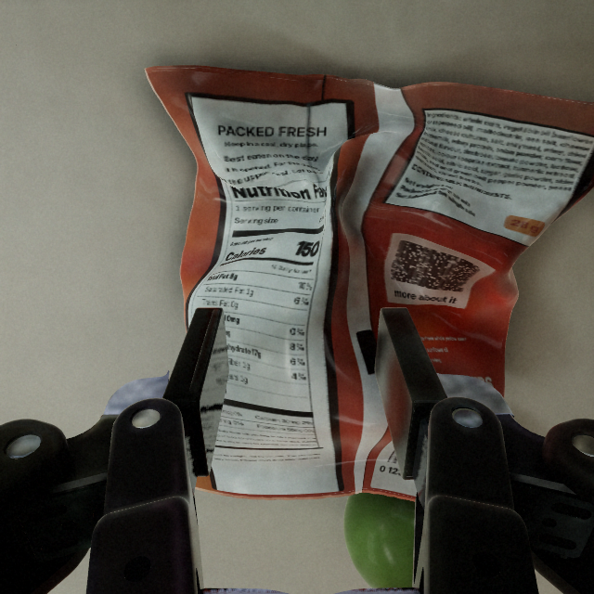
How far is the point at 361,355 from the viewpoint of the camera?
0.438 ft

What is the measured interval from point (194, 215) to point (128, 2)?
0.062 metres

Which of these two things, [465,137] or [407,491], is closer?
[465,137]

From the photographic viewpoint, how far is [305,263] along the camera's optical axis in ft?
0.416

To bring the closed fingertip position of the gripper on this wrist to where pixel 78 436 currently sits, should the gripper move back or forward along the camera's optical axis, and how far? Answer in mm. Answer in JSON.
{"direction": "back", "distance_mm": 44}

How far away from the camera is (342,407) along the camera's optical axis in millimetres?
132

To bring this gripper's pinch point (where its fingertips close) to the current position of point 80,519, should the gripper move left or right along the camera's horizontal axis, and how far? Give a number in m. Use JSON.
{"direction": "left", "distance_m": 0.037}

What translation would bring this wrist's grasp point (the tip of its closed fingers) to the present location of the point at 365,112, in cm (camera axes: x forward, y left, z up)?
(1.4, -1.9, 6.6)

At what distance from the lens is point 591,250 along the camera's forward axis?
171mm

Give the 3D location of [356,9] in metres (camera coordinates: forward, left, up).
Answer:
(0.135, -0.017, 0.082)

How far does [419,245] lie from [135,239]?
9.7 cm

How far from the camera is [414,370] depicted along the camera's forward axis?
98mm

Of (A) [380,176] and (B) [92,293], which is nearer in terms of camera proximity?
(A) [380,176]

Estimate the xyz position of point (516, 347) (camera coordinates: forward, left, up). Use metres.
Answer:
(0.190, -0.088, -0.020)

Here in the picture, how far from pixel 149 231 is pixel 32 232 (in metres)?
0.041

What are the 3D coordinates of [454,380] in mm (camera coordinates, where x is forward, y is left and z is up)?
(100, -33, -18)

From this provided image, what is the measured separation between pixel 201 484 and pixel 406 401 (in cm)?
10.4

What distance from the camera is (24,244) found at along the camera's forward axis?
168mm

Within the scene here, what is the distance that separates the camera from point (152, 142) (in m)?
0.152

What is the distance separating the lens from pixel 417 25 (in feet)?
0.449

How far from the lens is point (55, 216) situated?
0.163 meters

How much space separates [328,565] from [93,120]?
0.796ft

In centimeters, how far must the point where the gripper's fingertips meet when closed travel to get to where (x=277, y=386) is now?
1.7

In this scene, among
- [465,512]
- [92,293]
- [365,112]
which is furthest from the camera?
[92,293]

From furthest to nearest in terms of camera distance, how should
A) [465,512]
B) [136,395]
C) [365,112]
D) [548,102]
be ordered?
[365,112] → [548,102] → [136,395] → [465,512]

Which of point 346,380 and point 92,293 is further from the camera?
point 92,293

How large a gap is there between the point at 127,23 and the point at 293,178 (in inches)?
2.56
